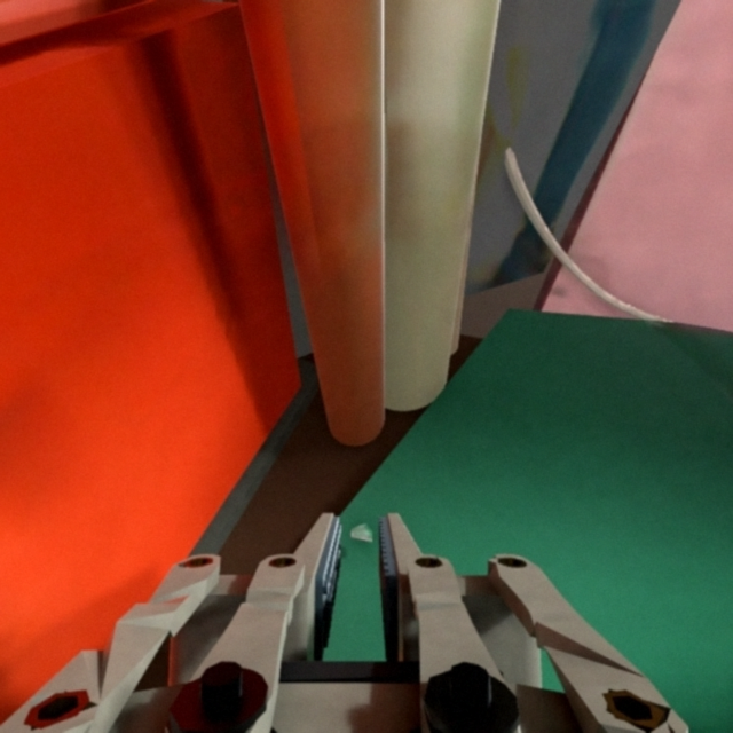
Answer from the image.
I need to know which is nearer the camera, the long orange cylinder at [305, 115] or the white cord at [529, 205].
The long orange cylinder is in front.

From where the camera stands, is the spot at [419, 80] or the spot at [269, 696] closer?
The spot at [269, 696] is nearer.

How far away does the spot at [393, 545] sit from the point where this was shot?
11.6 centimetres from the camera.

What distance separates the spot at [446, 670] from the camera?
Depth: 5.3 centimetres.

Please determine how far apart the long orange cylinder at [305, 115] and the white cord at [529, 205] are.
Roughly 21.4 centimetres in a straight line.

